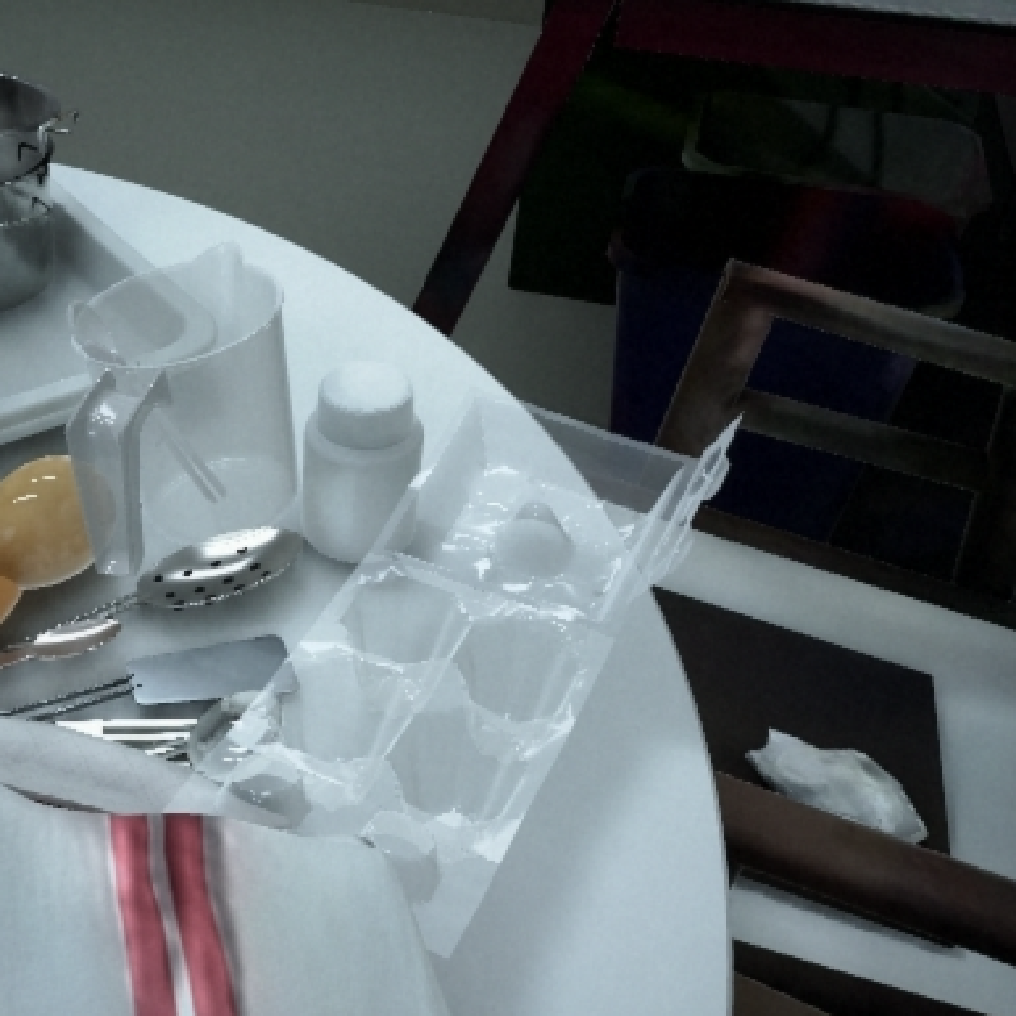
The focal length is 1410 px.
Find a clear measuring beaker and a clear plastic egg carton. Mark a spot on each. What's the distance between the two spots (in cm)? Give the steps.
Clear measuring beaker: at (198, 385), depth ≈ 49.4 cm
Clear plastic egg carton: at (488, 559), depth ≈ 52.3 cm
Difference across the image ≈ 12.2 cm
Depth difference = 52.3 - 49.4 = 2.9 cm
Total distance = √(difference across the image² + depth difference²) = √(12.2² + 2.9²) = 12.5 cm
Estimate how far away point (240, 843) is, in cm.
35.4
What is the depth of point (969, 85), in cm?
119.5
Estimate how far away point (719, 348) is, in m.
1.020
